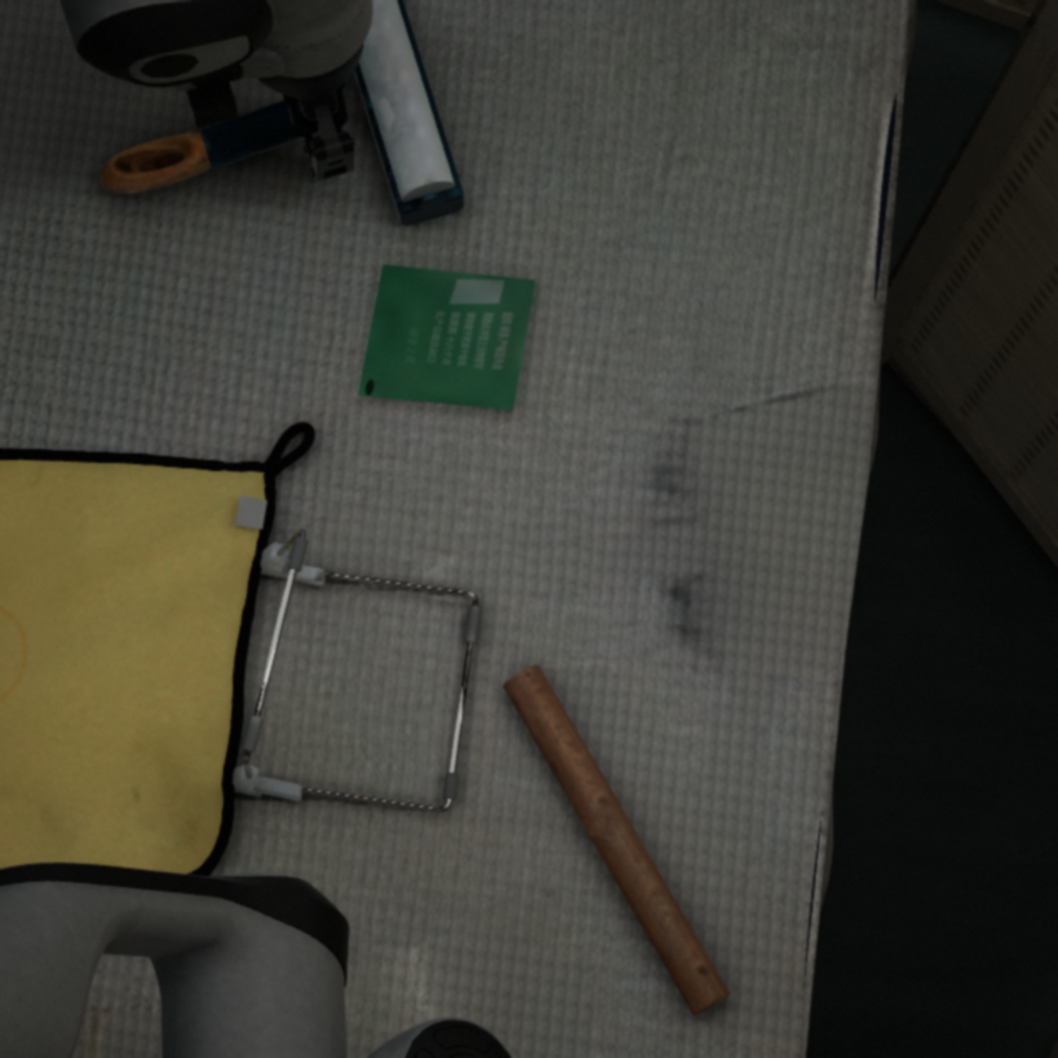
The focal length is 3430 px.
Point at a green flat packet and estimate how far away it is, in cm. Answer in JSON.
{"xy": [478, 321], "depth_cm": 219.6}
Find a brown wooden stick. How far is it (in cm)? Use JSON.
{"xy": [555, 743], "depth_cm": 210.9}
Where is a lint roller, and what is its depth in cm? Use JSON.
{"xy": [400, 139], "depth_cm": 218.0}
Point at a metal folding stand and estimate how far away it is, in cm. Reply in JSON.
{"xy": [294, 572], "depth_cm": 201.8}
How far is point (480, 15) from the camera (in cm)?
225.5
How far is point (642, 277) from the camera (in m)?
2.212
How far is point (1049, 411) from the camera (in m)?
2.702
